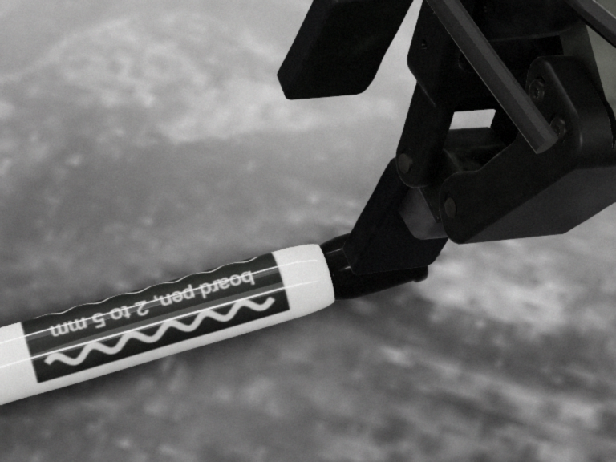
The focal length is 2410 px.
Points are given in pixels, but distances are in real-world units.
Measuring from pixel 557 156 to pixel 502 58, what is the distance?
0.048 metres

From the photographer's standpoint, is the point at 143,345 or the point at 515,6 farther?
the point at 143,345

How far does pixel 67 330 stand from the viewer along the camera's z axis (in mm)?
582

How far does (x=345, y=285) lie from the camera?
0.591 meters

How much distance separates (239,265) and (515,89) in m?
0.192

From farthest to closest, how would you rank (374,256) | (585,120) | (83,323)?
(83,323), (374,256), (585,120)

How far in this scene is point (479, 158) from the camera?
513 mm

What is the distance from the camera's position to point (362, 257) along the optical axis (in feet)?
1.784

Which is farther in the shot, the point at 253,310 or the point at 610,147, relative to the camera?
the point at 253,310

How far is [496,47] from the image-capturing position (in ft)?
1.660

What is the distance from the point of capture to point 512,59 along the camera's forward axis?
504mm

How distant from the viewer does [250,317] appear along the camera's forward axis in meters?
0.588

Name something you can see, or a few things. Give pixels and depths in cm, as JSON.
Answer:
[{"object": "marker", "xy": [283, 293], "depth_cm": 58.8}]

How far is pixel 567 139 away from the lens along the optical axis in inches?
17.98

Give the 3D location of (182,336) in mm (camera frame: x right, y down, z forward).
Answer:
(-30, 26, 586)

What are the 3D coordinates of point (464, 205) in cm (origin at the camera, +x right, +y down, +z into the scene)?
(3.2, -0.5, 49.5)
